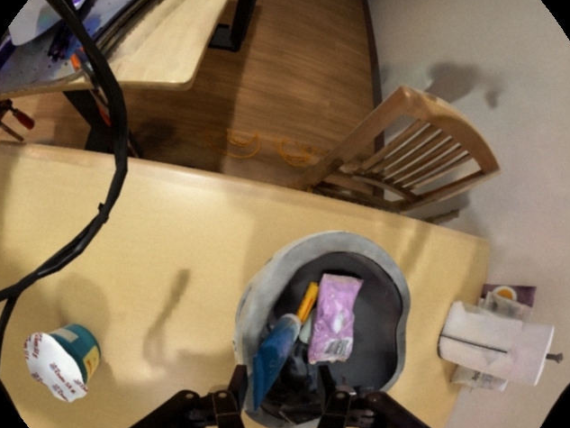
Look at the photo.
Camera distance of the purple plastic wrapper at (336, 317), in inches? about 9.3 inches
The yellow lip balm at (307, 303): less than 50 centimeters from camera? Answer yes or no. yes
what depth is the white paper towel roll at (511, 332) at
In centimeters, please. about 26.0 centimeters
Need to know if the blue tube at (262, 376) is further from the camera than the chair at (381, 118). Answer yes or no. no
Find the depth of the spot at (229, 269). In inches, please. about 11.5 inches
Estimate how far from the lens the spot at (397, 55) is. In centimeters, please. about 121.4 centimeters
